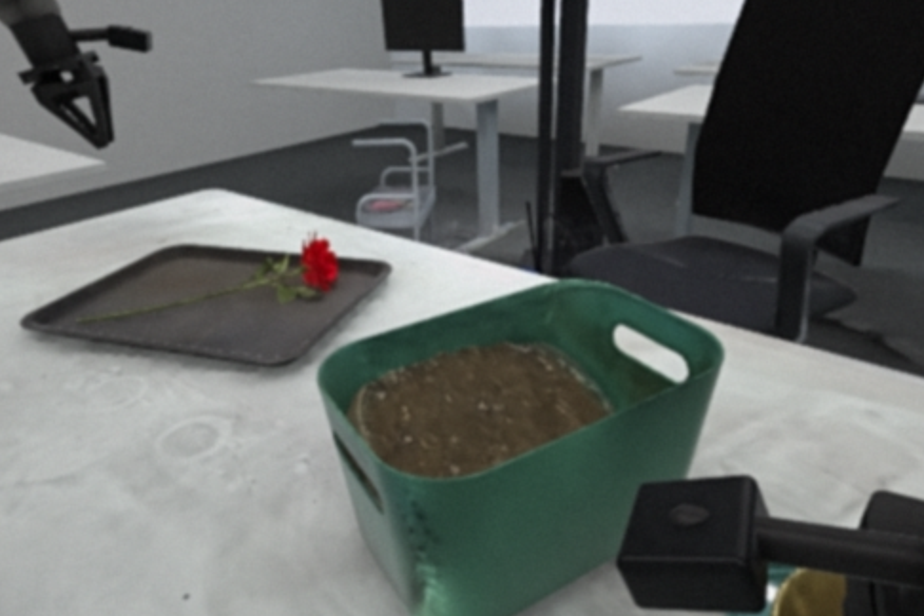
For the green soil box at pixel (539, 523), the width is 24.2 cm.
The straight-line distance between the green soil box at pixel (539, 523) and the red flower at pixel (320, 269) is 59.5 cm.
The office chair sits 123.3 cm from the camera.
